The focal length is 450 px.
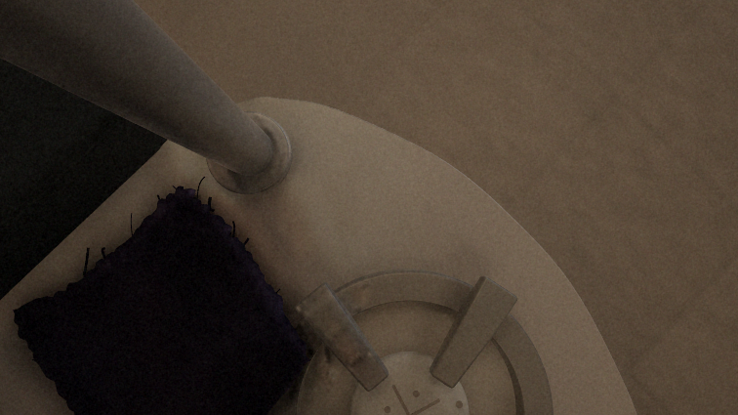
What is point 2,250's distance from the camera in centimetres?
29.6

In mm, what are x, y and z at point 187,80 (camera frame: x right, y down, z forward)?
(-46, -32, 114)

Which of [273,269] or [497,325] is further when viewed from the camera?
[273,269]

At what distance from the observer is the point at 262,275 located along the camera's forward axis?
0.681 feet

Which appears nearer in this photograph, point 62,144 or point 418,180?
point 418,180

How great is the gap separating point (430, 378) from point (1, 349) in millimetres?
204

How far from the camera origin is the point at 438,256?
22.0cm

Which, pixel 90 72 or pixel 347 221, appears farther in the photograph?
pixel 347 221

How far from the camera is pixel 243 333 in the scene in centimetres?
20.1

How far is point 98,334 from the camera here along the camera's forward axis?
8.18 inches

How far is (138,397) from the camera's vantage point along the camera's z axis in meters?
0.21

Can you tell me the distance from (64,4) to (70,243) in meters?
0.19

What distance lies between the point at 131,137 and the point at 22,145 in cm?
8.0

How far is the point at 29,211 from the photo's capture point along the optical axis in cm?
28.6

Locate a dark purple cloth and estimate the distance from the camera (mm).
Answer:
(114,352), 207 mm

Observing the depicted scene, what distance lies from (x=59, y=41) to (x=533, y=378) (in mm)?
209

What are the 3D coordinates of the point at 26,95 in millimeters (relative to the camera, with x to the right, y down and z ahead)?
(-158, -52, 210)

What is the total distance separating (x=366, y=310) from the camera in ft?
0.71
